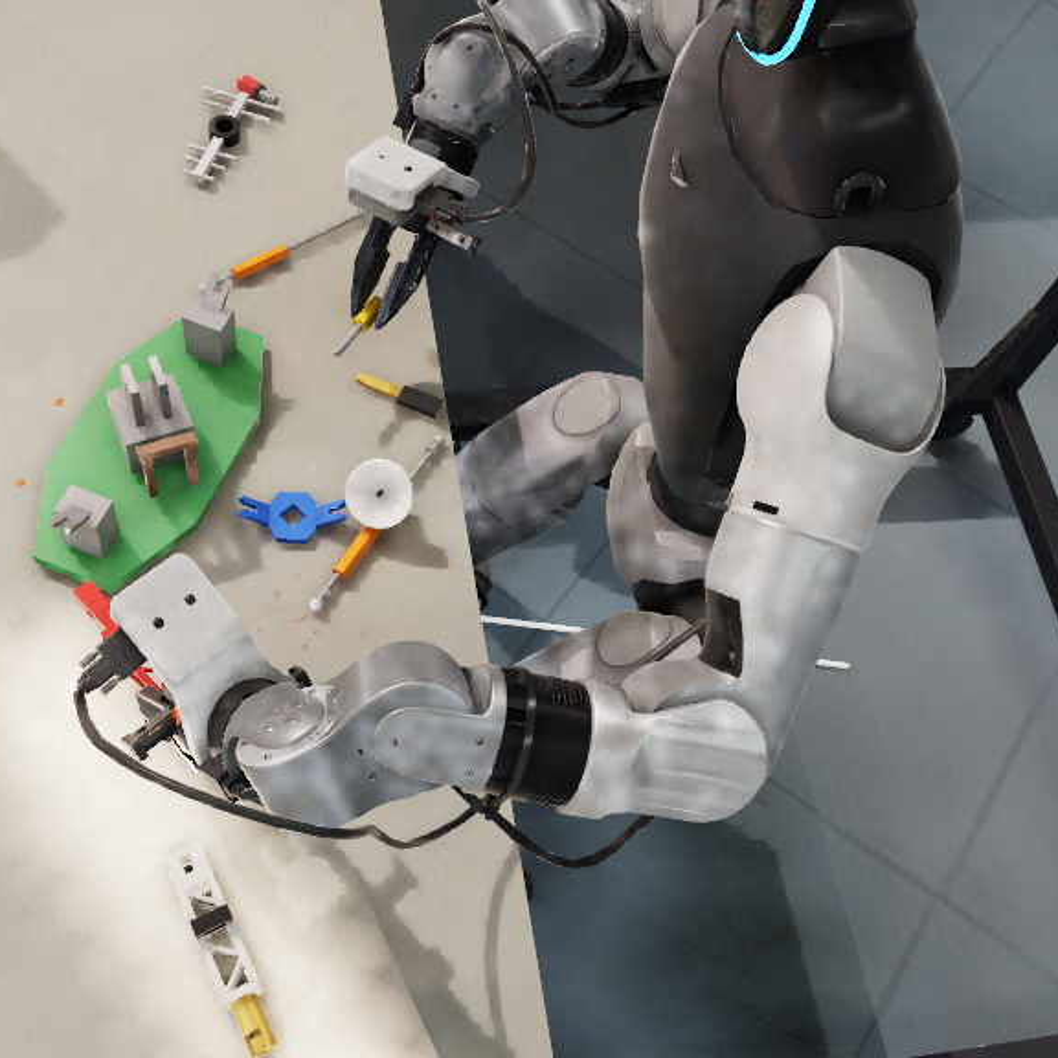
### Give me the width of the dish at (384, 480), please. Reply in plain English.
roughly 2 inches

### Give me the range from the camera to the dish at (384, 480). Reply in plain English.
Looks like 33 inches.

